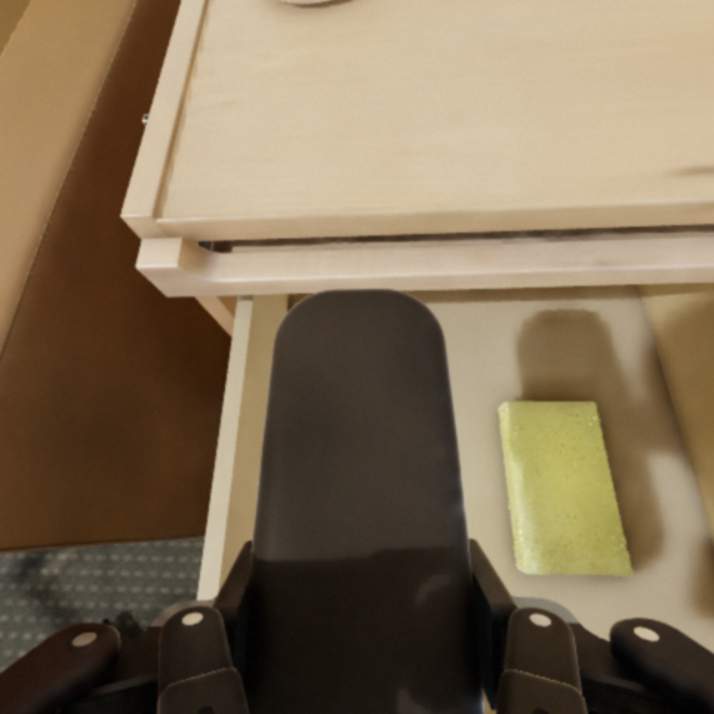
distance camera to the yellow-green sponge at (565, 462) (centimetres):
31.2
nearer to lens (pixel (320, 267) / pixel (541, 308)):
pixel (320, 267)
pixel (102, 442) depth estimate (centimetres):
32.3
camera-to-pixel (205, 489) distance (centimetres):
51.5
